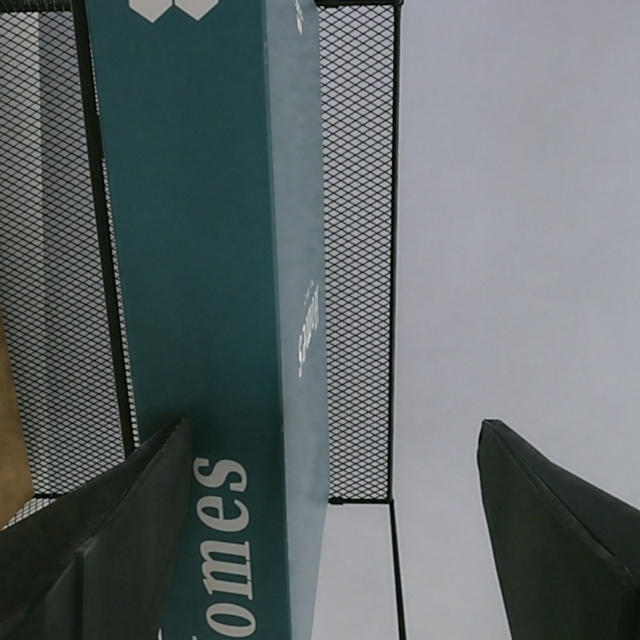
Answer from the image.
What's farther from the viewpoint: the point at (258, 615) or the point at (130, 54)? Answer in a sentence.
As for the point at (258, 615) and the point at (130, 54), the farther away is the point at (258, 615).
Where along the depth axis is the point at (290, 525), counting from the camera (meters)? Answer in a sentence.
The distance between the lens and the point at (290, 525) is 0.165 meters.
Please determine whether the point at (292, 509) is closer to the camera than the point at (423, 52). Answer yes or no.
yes
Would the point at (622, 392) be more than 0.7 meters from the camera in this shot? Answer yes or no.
no
